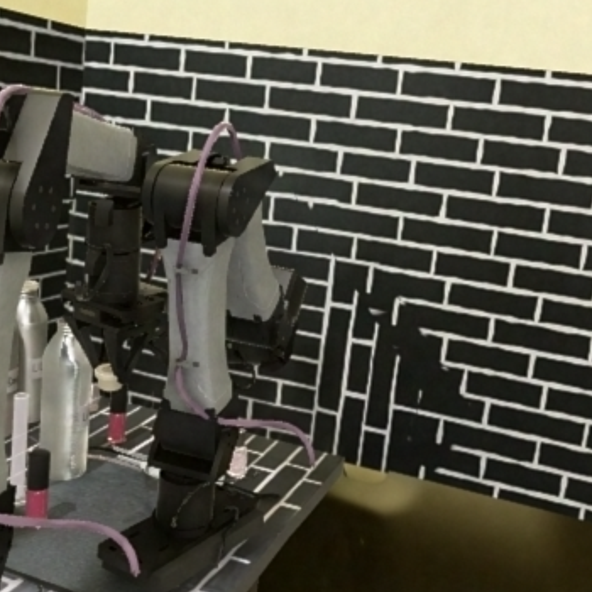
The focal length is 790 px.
**the depth at the spot at [92, 501]?**
100.3 cm

**Of the spot at [153, 349] and the spot at [168, 400], which sits deeper in the scene?**
the spot at [153, 349]

**Which is nearer in depth, the spot at [215, 215] or the spot at [14, 166]?**
the spot at [14, 166]

**What's nearer the camera in this picture, the spot at [104, 175] or the spot at [97, 467]?**
the spot at [104, 175]

